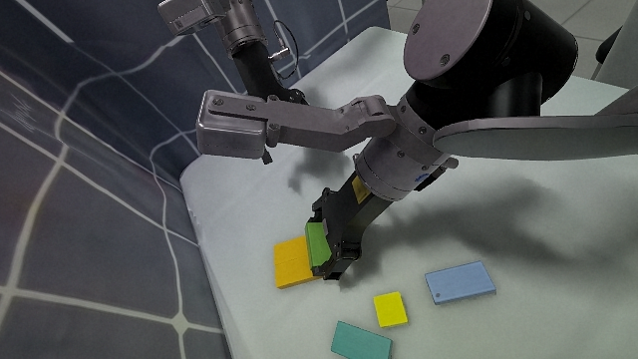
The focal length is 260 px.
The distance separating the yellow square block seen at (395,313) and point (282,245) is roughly 0.17 metres.
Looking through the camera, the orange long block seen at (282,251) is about 0.37 metres away.
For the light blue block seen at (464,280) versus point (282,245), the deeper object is point (282,245).
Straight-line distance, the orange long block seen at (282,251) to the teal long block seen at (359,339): 0.15 metres.
